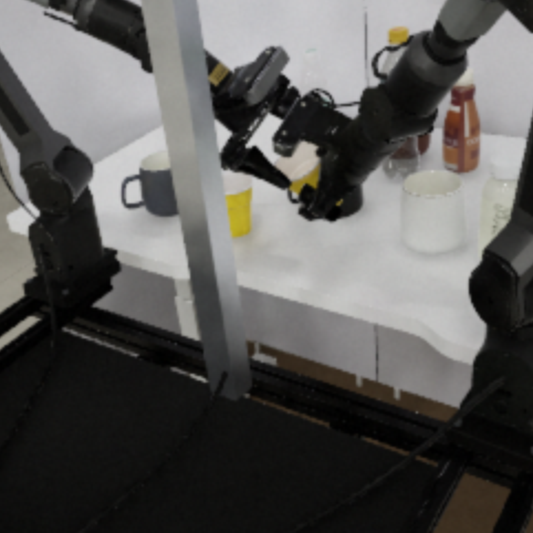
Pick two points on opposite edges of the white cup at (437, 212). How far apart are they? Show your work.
True span: about 8.6 cm
Edges: (400, 212), (466, 212)
Apparent span = 466 - 400 = 66 px
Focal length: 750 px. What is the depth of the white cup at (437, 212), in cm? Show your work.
Depth = focal length * true span / apparent span = 750 * 8.6 / 66 = 97.7 cm
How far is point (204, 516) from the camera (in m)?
0.700
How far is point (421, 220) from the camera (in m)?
1.015
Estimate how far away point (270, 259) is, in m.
1.084
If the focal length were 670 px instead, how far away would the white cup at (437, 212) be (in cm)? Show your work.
Depth = focal length * true span / apparent span = 670 * 8.6 / 66 = 87.3 cm
